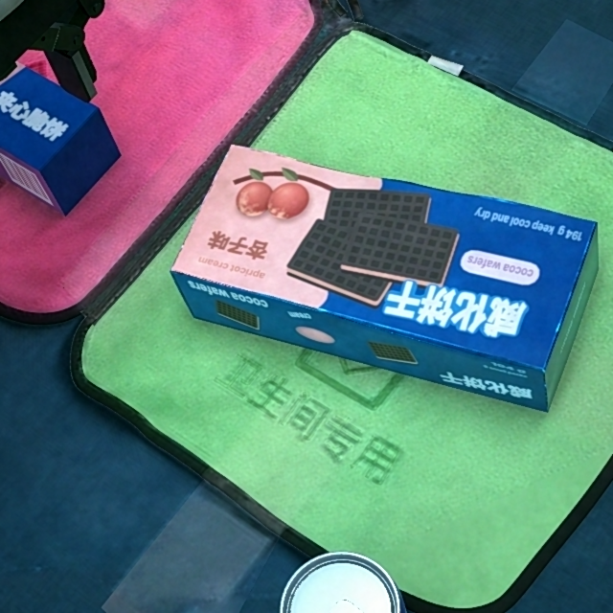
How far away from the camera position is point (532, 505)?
0.65 m

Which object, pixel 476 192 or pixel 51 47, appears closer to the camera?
pixel 51 47

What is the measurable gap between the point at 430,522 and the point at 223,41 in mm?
358

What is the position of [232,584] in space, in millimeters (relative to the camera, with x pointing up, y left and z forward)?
(-144, 38, 657)

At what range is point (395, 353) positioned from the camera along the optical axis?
67.8 centimetres

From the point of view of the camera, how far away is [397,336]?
2.154ft

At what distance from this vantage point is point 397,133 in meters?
0.78

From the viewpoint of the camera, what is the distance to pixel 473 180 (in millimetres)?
755

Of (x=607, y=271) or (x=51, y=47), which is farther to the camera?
(x=607, y=271)

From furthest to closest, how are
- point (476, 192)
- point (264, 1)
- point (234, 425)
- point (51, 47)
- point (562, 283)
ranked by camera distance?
point (264, 1)
point (476, 192)
point (234, 425)
point (562, 283)
point (51, 47)

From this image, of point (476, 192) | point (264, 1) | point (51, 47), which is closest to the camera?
point (51, 47)

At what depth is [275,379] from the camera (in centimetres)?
70.9

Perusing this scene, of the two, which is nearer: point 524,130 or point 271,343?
point 271,343

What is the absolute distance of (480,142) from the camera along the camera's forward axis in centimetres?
76.8

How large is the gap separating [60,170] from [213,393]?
0.548ft

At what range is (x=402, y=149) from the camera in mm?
773

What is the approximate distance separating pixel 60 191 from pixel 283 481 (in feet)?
0.75

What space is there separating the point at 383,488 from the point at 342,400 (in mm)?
56

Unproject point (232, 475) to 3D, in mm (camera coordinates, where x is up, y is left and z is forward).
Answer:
(-91, 40, 684)

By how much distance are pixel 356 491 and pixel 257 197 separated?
0.17 metres

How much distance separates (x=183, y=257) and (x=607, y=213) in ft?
0.80

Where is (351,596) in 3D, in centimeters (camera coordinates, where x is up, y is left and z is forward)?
(-12.3, -1.9, 54.2)

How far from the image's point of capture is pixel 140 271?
758 millimetres
